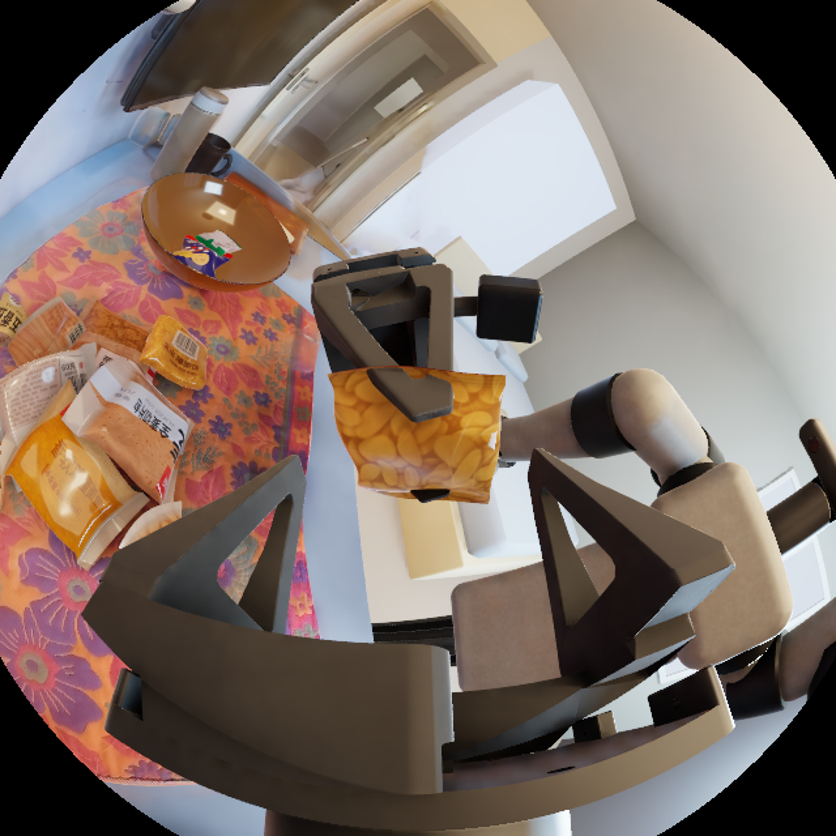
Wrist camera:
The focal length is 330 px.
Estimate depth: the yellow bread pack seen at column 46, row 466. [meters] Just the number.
0.145
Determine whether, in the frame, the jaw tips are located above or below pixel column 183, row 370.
below
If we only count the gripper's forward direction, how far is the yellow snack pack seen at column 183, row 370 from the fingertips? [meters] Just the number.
0.204
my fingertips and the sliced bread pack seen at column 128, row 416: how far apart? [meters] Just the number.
0.279
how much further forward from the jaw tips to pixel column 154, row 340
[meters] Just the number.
0.183
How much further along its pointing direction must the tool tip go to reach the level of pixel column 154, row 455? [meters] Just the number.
0.092
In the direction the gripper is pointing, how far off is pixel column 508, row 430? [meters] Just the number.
0.286
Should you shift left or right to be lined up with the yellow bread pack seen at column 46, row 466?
left
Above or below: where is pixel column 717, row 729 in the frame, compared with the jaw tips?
below
